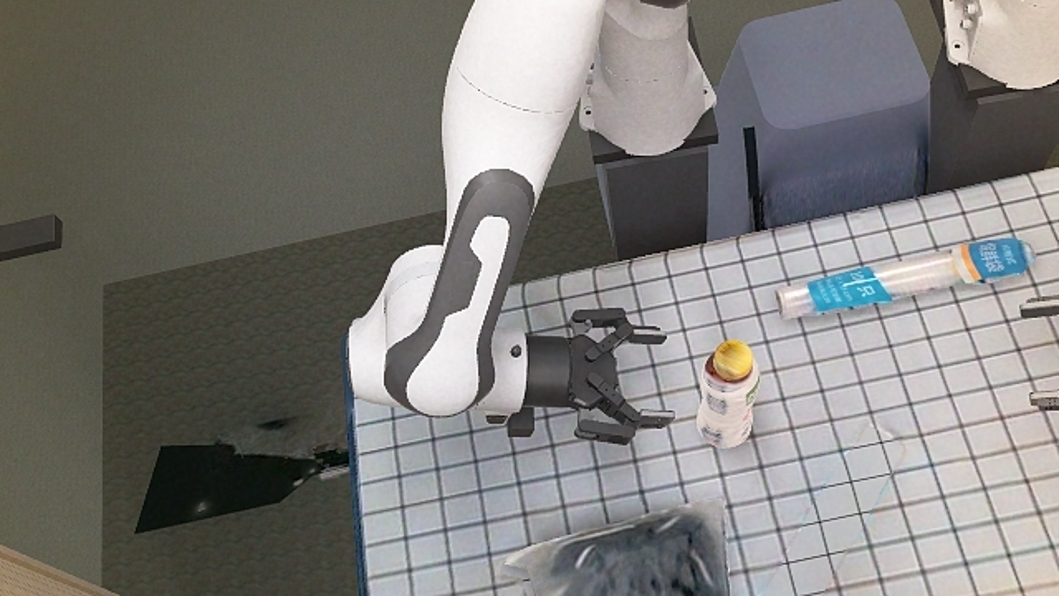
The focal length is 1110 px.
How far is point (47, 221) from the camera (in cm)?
244.9
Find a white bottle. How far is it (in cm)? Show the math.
Position in the image: (713, 424)
Edge pixels: (703, 398), (752, 404)
Apparent size = sqrt((752 - 703)^2 + (404 - 398)^2) = 49 px
True size ≈ 5.3 cm
Distance from the camera = focal length * true size / apparent size = 1110 * 5.3 / 49 = 120.1 cm
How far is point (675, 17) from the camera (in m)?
1.308
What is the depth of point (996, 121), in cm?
152.0
